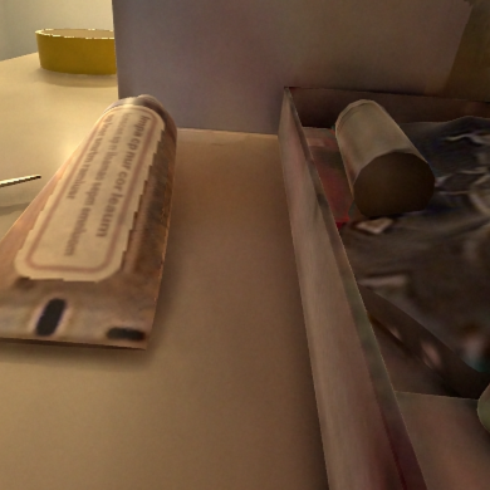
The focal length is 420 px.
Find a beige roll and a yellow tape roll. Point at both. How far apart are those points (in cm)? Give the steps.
Beige roll: at (377, 138), depth ≈ 11.0 cm
Yellow tape roll: at (89, 45), depth ≈ 29.6 cm
Offset in the image plane ≈ 17.7 cm
Depth offset = 29.6 - 11.0 = 18.6 cm
Distance = √(offset in the image plane² + depth offset²) = √(17.7² + 18.6²) = 25.7 cm
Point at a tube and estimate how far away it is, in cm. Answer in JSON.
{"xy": [123, 171], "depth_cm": 10.8}
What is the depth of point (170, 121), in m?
0.137
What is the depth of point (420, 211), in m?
0.104
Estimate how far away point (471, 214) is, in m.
0.094
